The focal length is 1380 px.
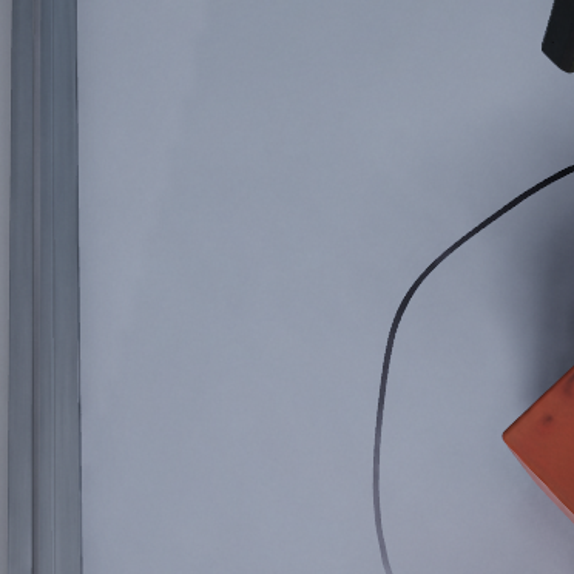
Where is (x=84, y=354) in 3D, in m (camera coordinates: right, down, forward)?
(-0.045, 0.015, 0.310)

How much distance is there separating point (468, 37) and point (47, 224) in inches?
4.14

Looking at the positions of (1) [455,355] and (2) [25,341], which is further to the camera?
(2) [25,341]

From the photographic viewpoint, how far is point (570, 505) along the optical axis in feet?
0.725

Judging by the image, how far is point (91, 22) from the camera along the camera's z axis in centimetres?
33.6

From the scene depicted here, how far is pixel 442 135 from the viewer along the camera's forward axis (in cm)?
30.0

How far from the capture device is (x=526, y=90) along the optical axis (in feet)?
0.976

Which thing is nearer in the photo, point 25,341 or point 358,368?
point 358,368

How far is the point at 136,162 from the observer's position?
0.321 metres

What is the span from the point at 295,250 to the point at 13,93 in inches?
3.33

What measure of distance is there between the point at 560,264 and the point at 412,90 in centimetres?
5.3

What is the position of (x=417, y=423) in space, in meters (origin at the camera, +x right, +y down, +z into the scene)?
(0.027, 0.028, 0.283)

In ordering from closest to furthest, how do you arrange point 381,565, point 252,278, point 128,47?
1. point 381,565
2. point 252,278
3. point 128,47

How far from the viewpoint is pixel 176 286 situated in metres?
0.308

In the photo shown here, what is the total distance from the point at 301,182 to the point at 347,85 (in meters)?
0.025

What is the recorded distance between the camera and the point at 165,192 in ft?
1.037

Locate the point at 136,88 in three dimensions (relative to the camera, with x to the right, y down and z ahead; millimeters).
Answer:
(-35, -47, 327)

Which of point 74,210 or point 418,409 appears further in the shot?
point 74,210

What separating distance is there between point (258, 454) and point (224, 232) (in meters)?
0.051

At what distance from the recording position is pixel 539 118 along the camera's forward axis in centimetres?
29.5

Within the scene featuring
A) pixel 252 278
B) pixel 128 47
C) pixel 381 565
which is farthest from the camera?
pixel 128 47

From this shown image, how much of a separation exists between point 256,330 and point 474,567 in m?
0.069

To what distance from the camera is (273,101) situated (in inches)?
12.40
